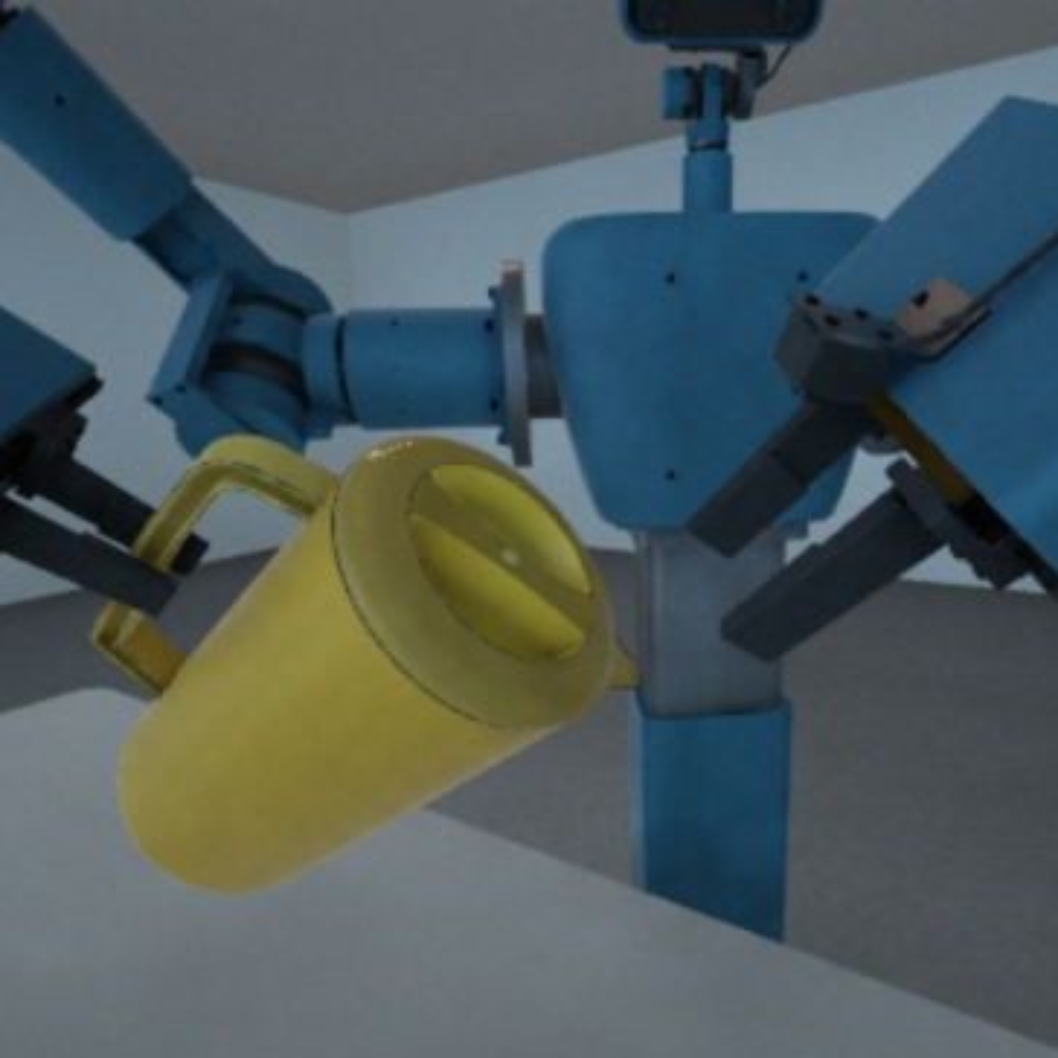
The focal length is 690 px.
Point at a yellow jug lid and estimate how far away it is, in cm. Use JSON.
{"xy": [513, 661], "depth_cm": 26.9}
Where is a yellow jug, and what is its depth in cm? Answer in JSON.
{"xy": [356, 742], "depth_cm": 27.4}
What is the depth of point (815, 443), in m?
0.246
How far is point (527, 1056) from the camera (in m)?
0.406
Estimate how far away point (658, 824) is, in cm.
64.7
